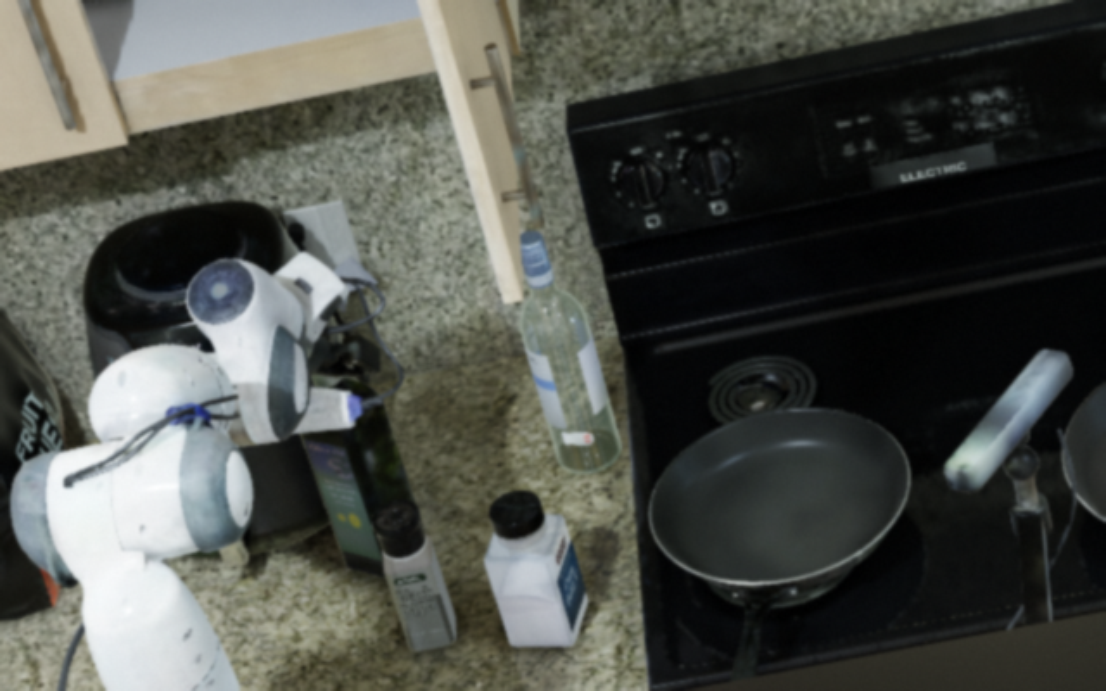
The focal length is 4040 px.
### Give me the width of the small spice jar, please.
6 centimeters

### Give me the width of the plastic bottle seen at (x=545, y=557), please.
10 centimeters

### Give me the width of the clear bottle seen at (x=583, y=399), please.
7 centimeters

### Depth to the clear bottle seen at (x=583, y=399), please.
440 centimeters

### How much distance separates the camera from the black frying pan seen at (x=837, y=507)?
422 centimeters

